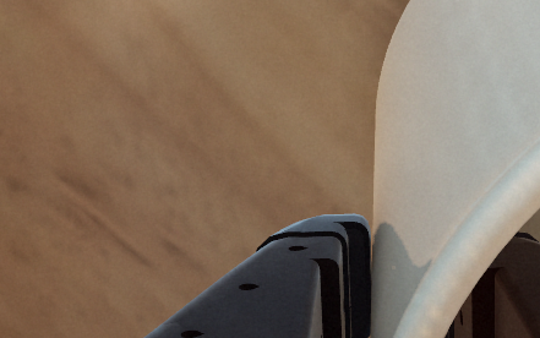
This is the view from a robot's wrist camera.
The surface at 274,112 lies at roughly 216 millimetres from the camera.
The surface at 288,86 lies at roughly 214 millimetres from the camera.
Relative to the camera, the surface at 530,67 sits at a depth of 107 millimetres.
Of the surface at 451,299 and the surface at 347,132, the one farther from the camera is the surface at 347,132.
The real-world distance between the surface at 0,17 and the surface at 274,112 is approximately 45 millimetres.
The z-distance from the camera to the surface at 47,137 is 221 millimetres.
